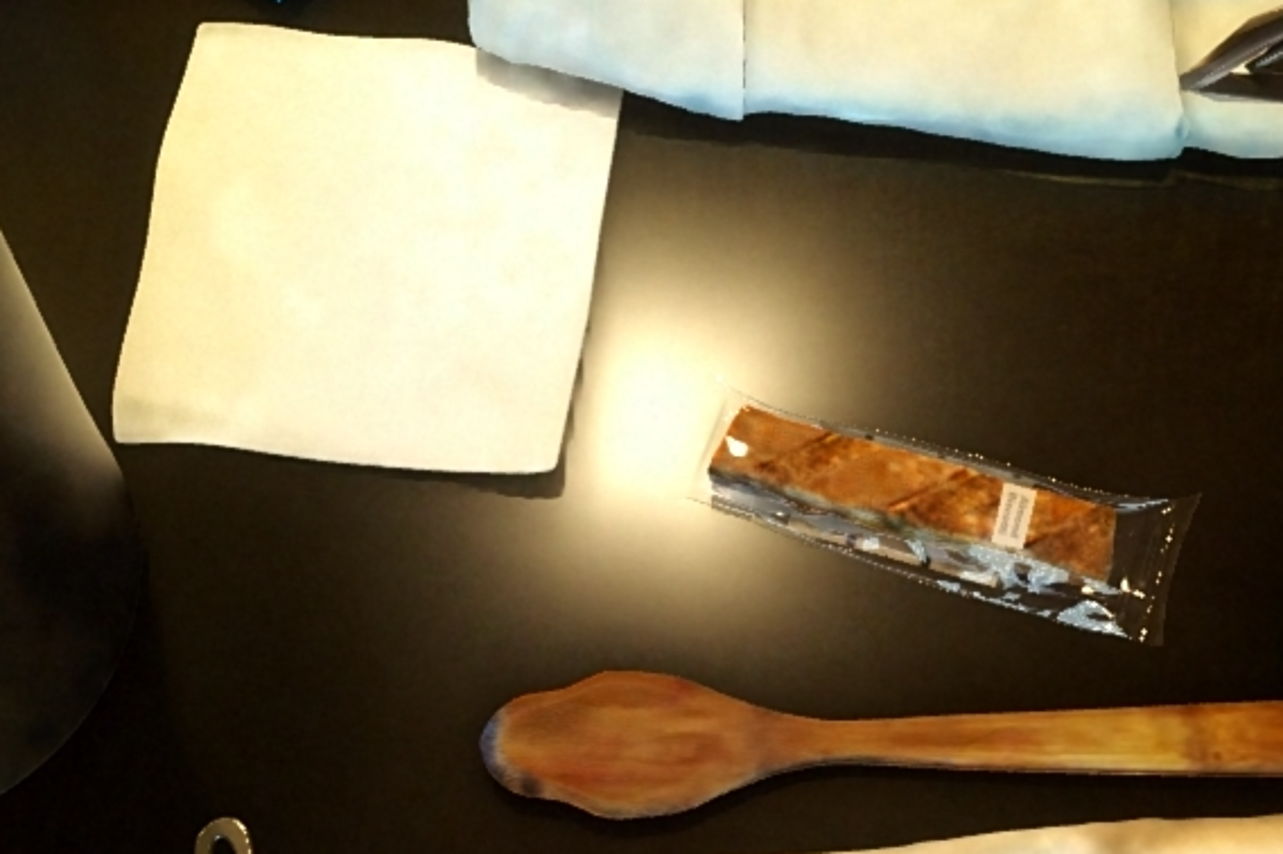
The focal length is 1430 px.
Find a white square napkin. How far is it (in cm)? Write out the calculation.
Pixel: (292, 220)
Endpoints: (149, 221), (591, 289)
Apparent span = sqrt((591 - 149)^2 + (289 - 221)^2) = 447 px
Real span: about 16.3 cm
Depth = focal length * real span / apparent span = 1430 * 16.3 / 447 = 52.1 cm
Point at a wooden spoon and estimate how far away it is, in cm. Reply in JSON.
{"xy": [667, 744], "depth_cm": 44.2}
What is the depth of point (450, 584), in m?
0.473
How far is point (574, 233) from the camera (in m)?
0.502
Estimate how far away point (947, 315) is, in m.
0.482
